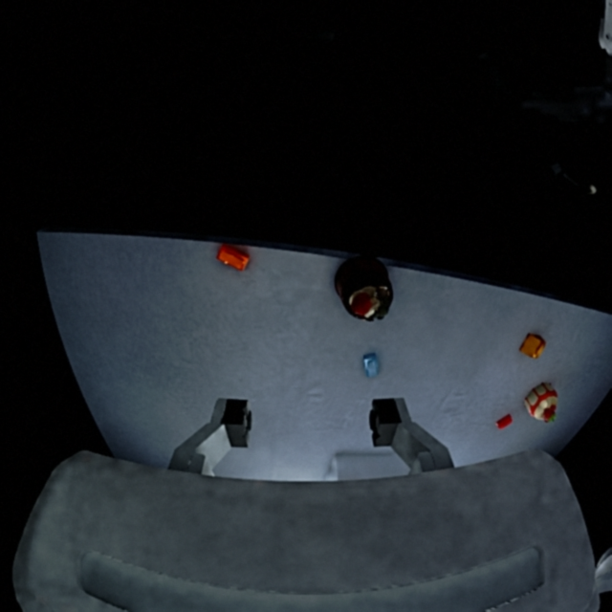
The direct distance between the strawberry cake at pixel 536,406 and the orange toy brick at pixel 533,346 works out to 6.0 inches.
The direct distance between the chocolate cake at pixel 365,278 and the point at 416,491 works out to 8.6 inches.
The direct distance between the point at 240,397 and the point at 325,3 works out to 22.7 inches.
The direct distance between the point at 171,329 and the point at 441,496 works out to 14.1 inches.
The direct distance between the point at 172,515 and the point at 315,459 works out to 19.0 inches.
